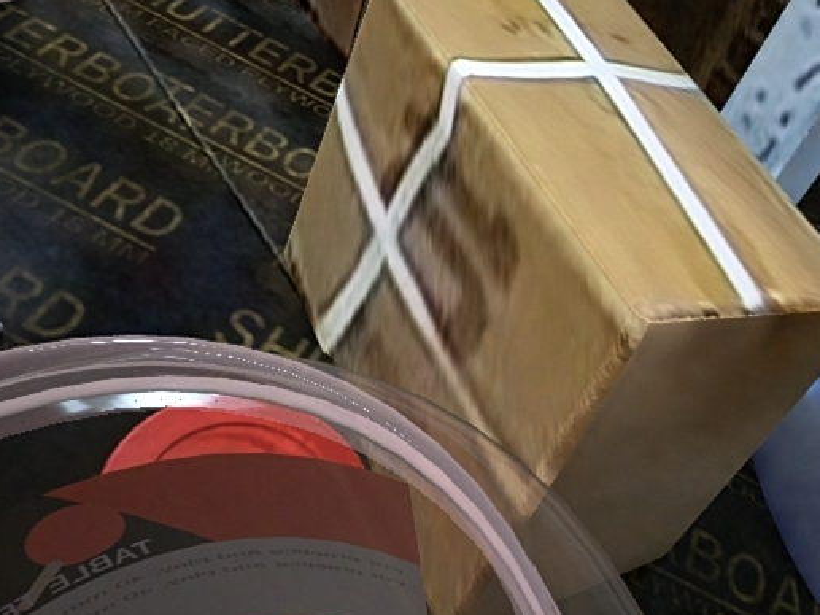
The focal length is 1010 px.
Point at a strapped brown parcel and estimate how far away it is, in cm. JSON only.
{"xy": [650, 264], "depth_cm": 38.2}
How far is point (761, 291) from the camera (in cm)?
40.3
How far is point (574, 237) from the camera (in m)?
0.383
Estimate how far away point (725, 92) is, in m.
0.636
